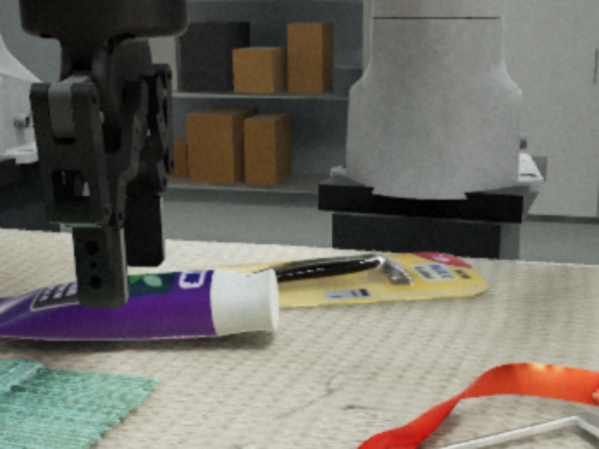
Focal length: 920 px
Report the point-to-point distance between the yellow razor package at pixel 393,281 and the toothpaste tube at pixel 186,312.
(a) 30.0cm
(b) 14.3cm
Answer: b
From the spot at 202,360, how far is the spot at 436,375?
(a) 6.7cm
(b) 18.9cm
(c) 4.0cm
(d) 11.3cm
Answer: d
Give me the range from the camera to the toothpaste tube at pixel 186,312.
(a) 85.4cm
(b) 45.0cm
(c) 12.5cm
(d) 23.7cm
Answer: b
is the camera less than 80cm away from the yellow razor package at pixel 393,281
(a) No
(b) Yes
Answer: b
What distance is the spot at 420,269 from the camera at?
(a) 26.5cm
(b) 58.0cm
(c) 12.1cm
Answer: b
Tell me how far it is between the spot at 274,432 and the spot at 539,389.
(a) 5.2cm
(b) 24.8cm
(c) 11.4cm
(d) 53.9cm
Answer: c
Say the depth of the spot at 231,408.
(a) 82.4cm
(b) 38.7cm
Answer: b
